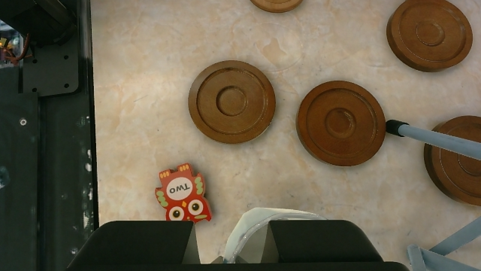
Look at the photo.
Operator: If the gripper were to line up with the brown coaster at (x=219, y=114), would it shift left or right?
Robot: left
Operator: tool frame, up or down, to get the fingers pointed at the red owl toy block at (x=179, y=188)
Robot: down
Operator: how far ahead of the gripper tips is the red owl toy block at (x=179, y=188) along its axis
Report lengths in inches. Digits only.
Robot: 4.7
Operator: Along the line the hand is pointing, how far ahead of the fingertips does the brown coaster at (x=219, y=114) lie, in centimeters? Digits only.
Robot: 17.4
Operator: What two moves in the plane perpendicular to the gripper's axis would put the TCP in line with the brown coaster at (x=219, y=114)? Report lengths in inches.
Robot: 0.5 to the left, then 1.8 up
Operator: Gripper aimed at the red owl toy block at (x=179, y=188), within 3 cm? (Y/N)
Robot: N
